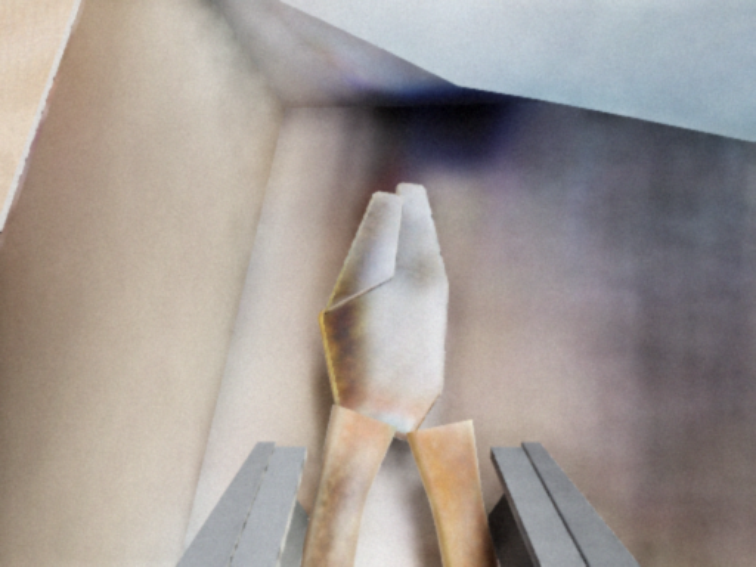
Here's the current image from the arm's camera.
Need the left-right offset of the spot at <145, 244> wrt the fingertips. (in inches) Just the number. Positive means right. -> -2.4
What side-to-side motion aligns the claw with the spot at <527, 374>? (in inches) Just the number. Use signs: + is right. -> 1.4
What is the distance that the fingertips are from the spot at <547, 160>? (in inches) Just the number. -> 4.1
From the tips of the fingers, how far forward along the approach axis is the spot at <145, 244>? (in inches) Just the number. -> 0.3
